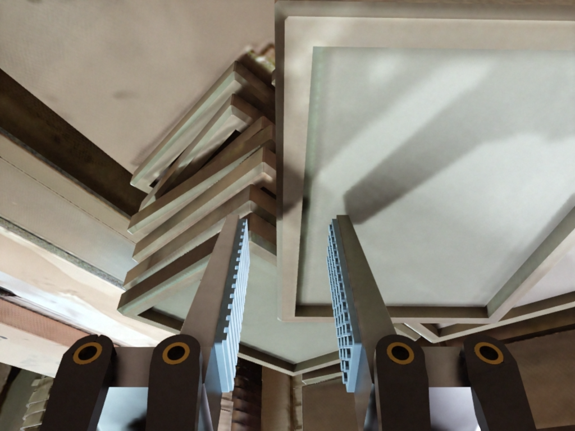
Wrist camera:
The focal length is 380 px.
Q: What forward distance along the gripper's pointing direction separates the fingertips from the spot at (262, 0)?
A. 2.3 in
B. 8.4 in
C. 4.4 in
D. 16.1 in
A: C. 4.4 in
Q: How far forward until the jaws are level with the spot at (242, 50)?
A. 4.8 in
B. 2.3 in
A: A. 4.8 in
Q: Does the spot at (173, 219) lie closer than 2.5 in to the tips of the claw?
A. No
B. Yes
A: A. No
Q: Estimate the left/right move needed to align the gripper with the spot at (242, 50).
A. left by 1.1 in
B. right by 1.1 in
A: A. left by 1.1 in
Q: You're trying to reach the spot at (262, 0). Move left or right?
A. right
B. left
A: B. left
